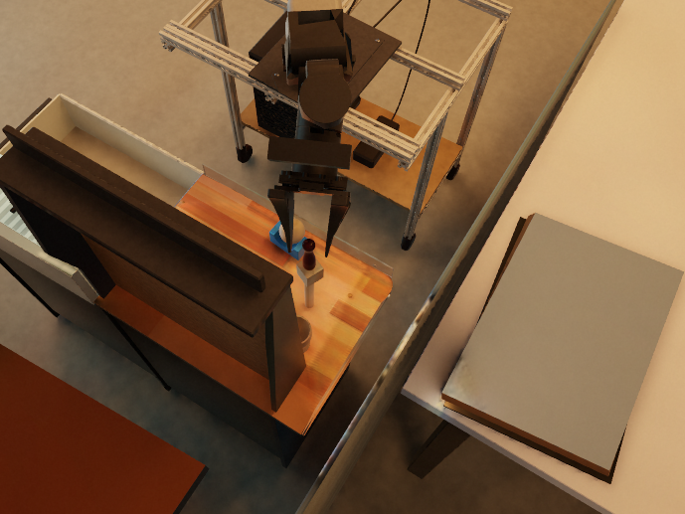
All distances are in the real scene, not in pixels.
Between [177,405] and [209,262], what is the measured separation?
93.2 centimetres

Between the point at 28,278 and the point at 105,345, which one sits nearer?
the point at 28,278

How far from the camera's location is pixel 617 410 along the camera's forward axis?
0.775 metres

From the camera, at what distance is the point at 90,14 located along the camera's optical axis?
2017 mm

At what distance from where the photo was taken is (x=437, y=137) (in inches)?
48.31

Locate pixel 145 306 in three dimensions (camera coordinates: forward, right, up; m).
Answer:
(1.002, -0.315, -0.079)

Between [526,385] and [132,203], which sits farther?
[526,385]

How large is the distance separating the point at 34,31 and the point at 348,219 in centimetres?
119.3

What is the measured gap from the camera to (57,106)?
47.11 inches

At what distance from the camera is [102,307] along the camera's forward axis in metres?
0.999

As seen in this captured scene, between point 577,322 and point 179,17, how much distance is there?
66.54 inches

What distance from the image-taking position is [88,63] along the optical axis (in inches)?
75.80

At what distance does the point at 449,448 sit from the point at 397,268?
636mm

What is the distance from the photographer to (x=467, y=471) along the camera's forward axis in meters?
1.427

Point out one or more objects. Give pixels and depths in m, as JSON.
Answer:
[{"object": "grey rectangular slab", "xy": [609, 301], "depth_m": 0.840}]

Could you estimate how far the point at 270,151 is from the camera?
0.685 meters

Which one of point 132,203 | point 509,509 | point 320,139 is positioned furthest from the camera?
point 509,509

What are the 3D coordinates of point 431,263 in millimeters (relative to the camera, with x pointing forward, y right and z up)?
(1658, 234, -18)
